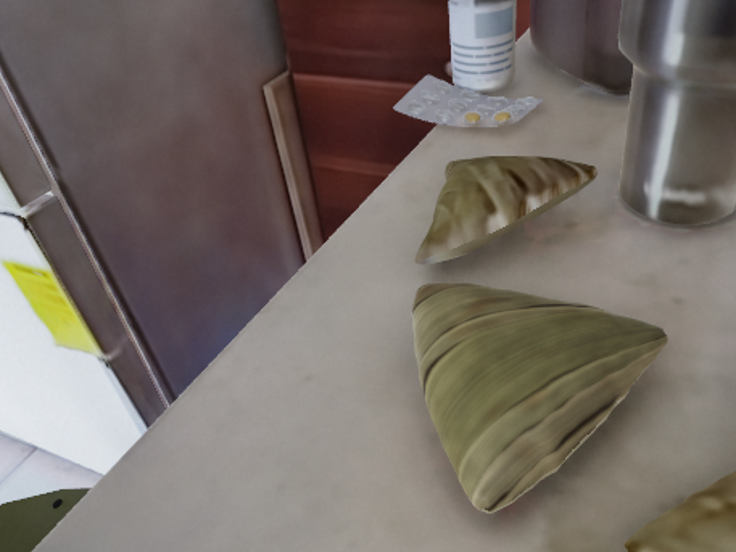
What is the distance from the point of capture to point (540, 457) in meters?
0.211

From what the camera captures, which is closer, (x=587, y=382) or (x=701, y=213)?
(x=587, y=382)

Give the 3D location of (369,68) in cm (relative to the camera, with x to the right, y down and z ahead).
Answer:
(0.5, -33.0, 102.0)

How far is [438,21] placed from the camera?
0.919m

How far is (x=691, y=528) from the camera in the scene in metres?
0.180

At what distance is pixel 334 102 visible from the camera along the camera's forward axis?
1.093 metres

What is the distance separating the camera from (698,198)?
337mm

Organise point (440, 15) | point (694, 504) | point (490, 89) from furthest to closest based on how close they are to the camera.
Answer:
point (440, 15)
point (490, 89)
point (694, 504)

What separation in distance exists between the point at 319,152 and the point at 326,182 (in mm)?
63

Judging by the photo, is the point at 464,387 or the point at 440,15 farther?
the point at 440,15

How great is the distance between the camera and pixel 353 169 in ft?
3.805

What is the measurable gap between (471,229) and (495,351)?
11.1 centimetres

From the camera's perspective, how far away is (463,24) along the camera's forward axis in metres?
0.510

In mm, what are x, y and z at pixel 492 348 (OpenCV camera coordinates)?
(47, 28, 232)

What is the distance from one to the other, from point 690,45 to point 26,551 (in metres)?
0.858

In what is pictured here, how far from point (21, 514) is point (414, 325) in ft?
2.502

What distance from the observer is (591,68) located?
50.7 centimetres
